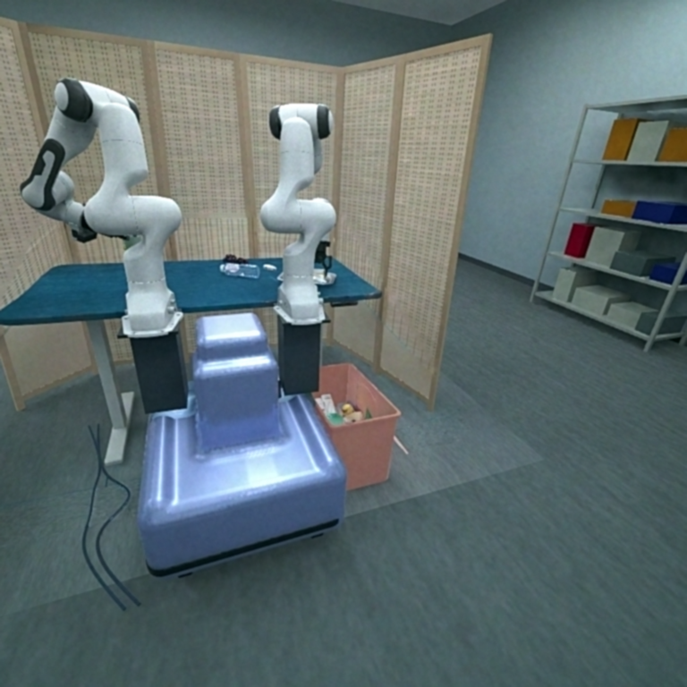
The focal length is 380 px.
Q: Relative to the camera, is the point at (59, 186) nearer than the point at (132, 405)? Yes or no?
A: yes
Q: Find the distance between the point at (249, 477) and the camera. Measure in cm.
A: Maybe 116 cm.
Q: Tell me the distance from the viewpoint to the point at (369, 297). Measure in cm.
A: It's about 168 cm away.
